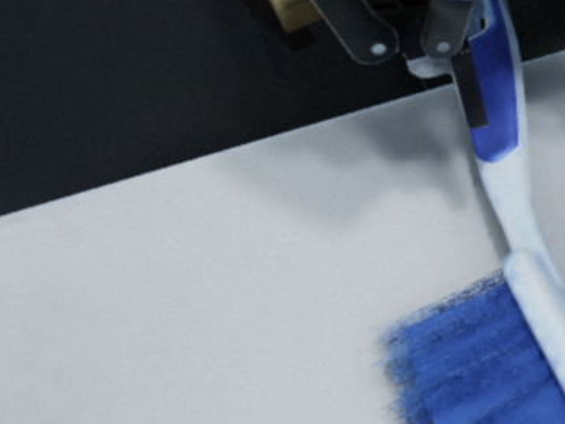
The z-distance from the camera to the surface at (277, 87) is 61.3 inches.
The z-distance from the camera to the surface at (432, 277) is 15.9 inches.
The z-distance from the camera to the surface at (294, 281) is 16.5 inches.
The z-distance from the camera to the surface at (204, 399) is 15.9 inches.
